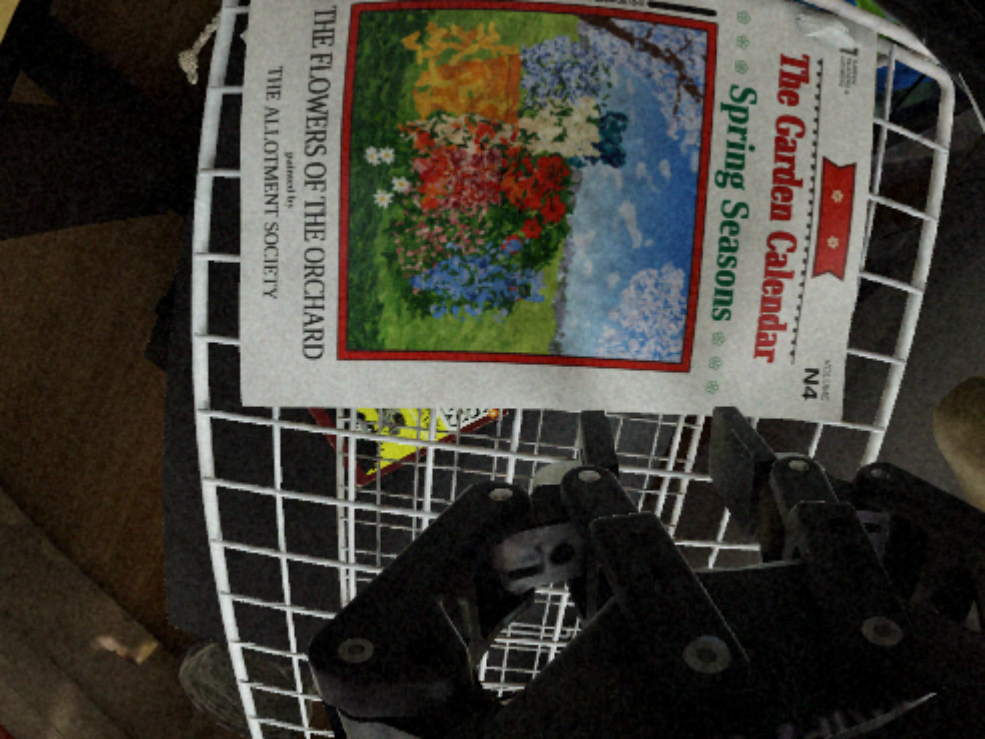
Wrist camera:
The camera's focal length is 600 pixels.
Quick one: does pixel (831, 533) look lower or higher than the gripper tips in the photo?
Lower.
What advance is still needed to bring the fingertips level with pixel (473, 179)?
16 millimeters.
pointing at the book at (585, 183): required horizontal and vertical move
Left by 20 millimeters / up by 71 millimeters.
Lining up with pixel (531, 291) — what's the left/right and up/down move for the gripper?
Left by 35 millimeters / up by 40 millimeters.
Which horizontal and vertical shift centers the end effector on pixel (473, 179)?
Left by 52 millimeters / up by 72 millimeters.
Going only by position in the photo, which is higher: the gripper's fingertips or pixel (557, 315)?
Pixel (557, 315).
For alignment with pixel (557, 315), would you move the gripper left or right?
Left.
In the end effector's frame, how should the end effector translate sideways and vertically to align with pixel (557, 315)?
Left by 28 millimeters / up by 33 millimeters.
